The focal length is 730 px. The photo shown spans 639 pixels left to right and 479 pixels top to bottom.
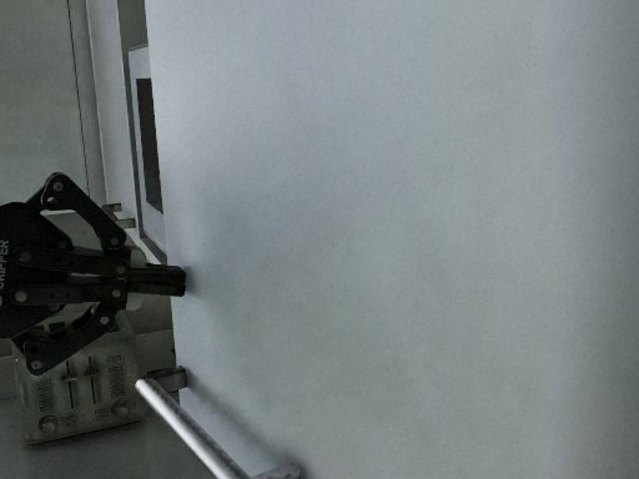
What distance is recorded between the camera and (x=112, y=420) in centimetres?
160.1

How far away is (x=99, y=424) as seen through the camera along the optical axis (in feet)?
5.215

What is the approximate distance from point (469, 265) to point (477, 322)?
0.020 metres

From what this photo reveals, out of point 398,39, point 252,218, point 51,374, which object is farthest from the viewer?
point 51,374

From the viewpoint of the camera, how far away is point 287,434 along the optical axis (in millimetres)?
392

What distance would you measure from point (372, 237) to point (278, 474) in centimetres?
15.1

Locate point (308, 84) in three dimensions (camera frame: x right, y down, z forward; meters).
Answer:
(-0.005, -0.068, 0.318)

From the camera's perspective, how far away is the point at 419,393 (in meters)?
0.283

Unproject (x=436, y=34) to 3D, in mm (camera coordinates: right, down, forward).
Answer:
(39, -69, 243)

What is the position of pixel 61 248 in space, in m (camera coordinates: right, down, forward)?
(-0.158, 0.006, 0.445)

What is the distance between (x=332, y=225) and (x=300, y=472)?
140 mm

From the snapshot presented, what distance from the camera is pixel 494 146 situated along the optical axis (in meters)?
0.228

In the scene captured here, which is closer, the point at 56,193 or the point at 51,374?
the point at 56,193

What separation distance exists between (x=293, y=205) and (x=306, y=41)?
3.03 inches

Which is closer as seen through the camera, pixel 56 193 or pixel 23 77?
pixel 56 193

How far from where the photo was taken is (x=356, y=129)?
0.292 m

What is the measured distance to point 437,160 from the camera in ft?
0.829

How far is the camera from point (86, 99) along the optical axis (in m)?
1.436

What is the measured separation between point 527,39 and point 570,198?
0.048 meters

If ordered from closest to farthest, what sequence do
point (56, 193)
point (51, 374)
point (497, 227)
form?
point (497, 227), point (56, 193), point (51, 374)

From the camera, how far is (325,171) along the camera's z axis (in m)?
0.317

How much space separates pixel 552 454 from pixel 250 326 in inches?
8.47

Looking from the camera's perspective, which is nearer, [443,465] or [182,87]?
[443,465]
